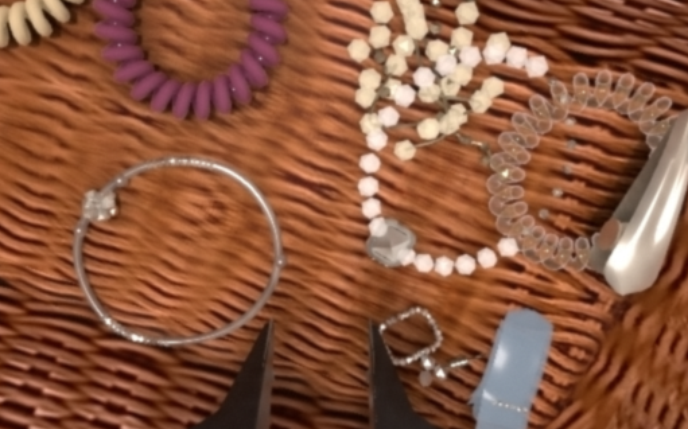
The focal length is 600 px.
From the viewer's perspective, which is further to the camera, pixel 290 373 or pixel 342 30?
pixel 290 373

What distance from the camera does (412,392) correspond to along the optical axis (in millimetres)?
190

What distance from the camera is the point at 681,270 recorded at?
0.172m

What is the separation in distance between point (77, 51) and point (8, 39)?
0.73 inches

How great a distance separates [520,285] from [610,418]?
0.048m

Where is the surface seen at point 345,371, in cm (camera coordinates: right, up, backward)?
(0.0, -5.0, -18.7)

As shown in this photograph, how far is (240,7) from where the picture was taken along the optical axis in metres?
0.161

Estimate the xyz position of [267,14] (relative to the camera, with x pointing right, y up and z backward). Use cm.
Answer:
(-2.0, 5.3, -15.8)

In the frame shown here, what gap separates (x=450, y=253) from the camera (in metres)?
0.179

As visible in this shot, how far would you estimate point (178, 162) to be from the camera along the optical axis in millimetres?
168

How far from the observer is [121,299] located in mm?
180

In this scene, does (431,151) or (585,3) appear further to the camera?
(431,151)

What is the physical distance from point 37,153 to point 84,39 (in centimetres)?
3.5

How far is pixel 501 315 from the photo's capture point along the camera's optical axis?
184mm

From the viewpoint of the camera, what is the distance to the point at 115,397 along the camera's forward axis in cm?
16.5

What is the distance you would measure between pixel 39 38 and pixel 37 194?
0.044m
